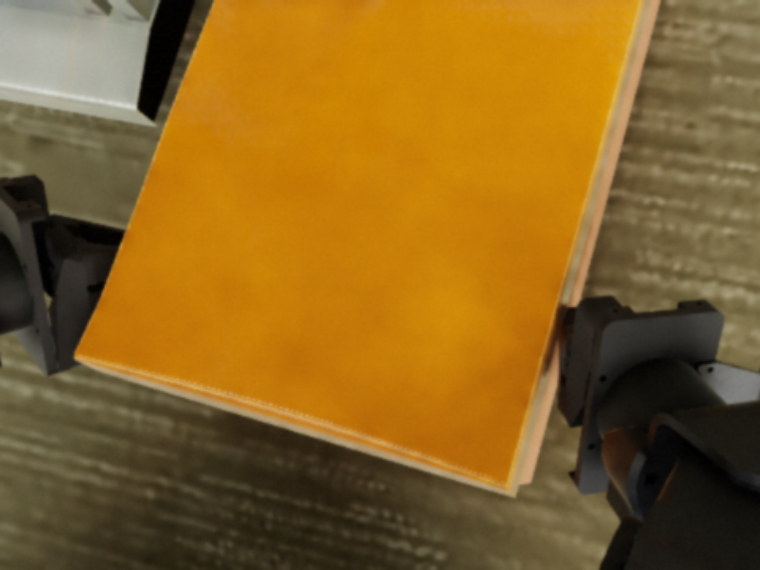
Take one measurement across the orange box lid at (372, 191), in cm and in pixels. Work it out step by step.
Actual size ≈ 25.3 cm
Edges: (161, 134), (582, 249)
Size in pixels = √((582 − 161)² + (249 − 134)²) = 436 px
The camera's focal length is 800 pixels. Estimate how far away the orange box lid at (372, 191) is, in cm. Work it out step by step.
Distance from the camera = focal length × actual size / size in pixels = 800 × 25.3 / 436 = 46.4 cm
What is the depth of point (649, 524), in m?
0.28
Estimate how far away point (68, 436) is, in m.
0.61
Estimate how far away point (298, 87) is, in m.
0.46
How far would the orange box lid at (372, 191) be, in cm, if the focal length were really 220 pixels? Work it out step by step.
Distance from the camera = focal length × actual size / size in pixels = 220 × 25.3 / 436 = 12.8 cm
